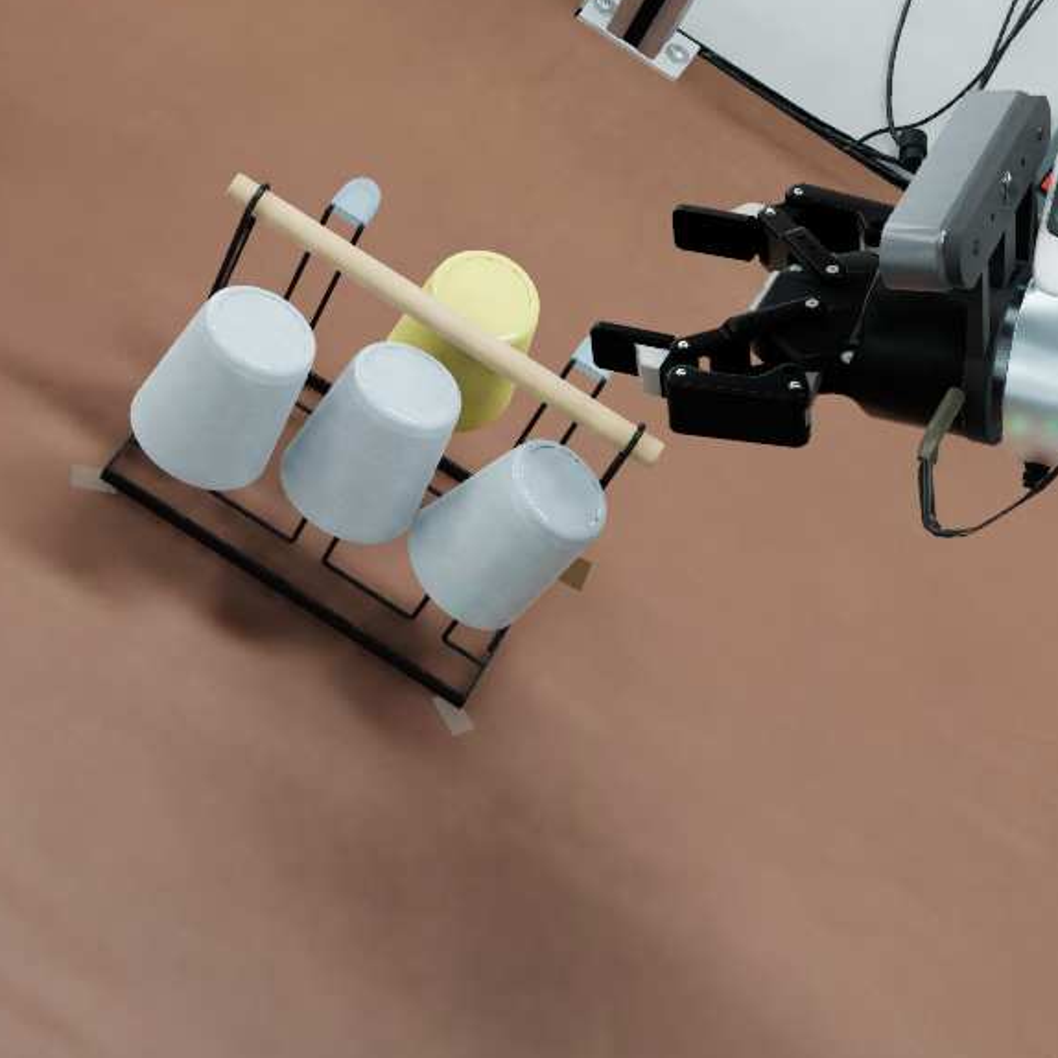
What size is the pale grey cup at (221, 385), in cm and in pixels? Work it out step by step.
True size ≈ 10.1 cm
Endpoints: (176, 477), (269, 291)
Size in the image = √((269 - 176)² + (477 - 291)²) = 208 px
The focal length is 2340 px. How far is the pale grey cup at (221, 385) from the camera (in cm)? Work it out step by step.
Depth = focal length · true size / size in the image = 2340 · 10.1 / 208 = 113.6 cm
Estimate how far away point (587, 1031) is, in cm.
115.7
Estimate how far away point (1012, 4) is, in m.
1.803
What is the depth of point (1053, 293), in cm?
92.1
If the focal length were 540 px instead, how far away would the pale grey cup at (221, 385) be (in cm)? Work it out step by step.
Depth = focal length · true size / size in the image = 540 · 10.1 / 208 = 26.2 cm
